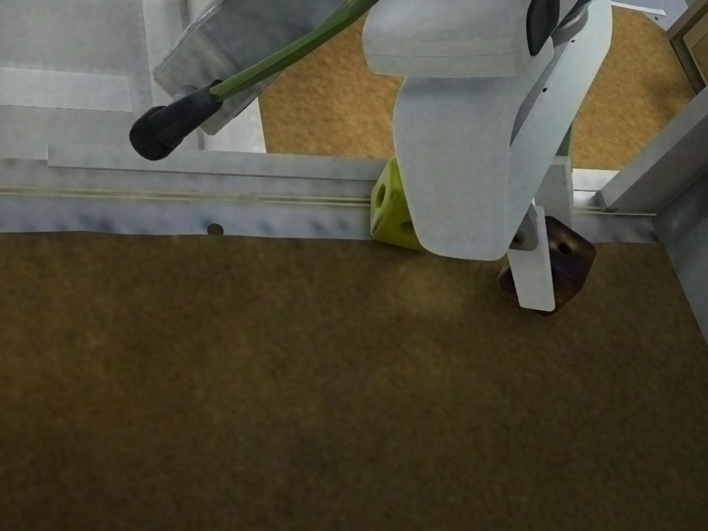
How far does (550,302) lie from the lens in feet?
1.476

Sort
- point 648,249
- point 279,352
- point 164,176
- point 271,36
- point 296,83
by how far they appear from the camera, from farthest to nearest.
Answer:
1. point 296,83
2. point 648,249
3. point 164,176
4. point 279,352
5. point 271,36

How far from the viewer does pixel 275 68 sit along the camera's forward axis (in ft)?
1.042

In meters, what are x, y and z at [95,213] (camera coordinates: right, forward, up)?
(-0.131, 0.425, 0.026)

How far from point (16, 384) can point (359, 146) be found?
1.735 feet

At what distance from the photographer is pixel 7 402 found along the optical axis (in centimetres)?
36.1

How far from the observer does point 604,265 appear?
1.747ft

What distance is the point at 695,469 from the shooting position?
474 millimetres

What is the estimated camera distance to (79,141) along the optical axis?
71.8 centimetres

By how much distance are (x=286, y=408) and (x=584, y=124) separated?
0.709 m

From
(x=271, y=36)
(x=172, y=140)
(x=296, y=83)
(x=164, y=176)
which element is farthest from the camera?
(x=296, y=83)

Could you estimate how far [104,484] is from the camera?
358 millimetres

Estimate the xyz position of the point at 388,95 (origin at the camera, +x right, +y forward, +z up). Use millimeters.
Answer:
(37, 897, 182)

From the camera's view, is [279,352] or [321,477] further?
[279,352]

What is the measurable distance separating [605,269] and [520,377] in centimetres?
11.1

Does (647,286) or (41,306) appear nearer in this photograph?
(41,306)

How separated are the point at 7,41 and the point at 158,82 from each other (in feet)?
1.466

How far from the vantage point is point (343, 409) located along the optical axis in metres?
0.415

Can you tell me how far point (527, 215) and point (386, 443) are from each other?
0.131m

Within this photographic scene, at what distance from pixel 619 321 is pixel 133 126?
31.6cm

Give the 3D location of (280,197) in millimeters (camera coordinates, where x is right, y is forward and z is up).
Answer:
(-41, 471, 38)

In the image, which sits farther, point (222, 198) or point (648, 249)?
point (648, 249)

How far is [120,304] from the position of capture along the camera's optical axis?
0.402 metres
